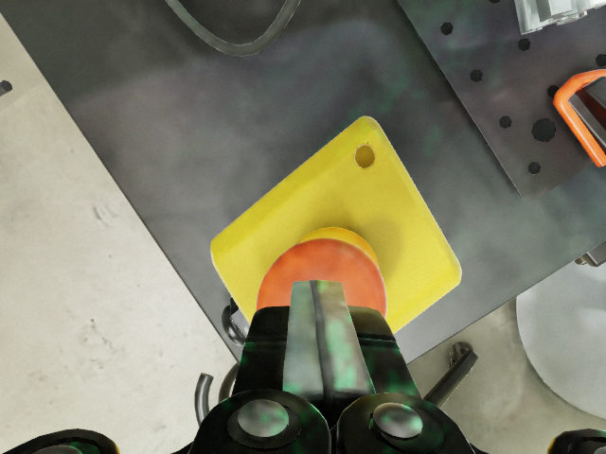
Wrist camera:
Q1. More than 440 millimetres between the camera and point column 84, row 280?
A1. yep

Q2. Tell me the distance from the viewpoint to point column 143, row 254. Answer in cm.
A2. Estimated at 103.2 centimetres.

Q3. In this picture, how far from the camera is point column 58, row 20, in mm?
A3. It's roughly 209 millimetres from the lens.

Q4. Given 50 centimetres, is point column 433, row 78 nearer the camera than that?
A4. yep

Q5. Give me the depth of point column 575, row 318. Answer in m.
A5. 1.020 metres, roughly.

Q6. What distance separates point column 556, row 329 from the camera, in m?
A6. It's 1.024 metres away.

